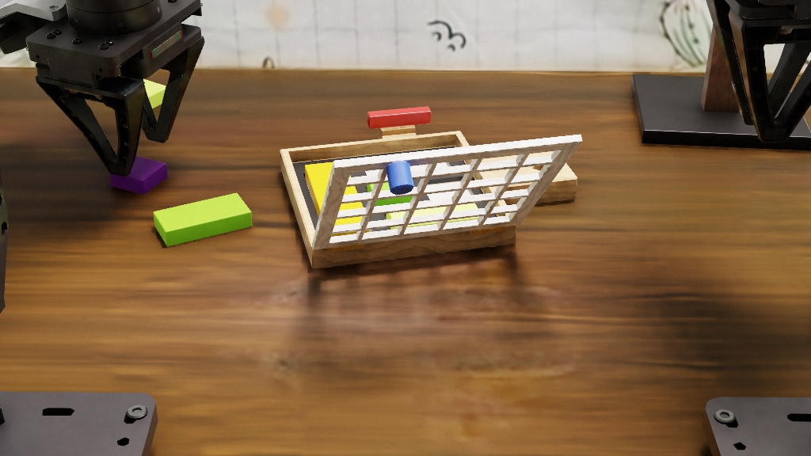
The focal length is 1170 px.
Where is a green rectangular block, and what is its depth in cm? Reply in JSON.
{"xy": [199, 219], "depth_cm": 72.9}
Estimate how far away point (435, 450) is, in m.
0.57
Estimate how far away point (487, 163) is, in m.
0.61
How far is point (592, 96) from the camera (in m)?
0.91
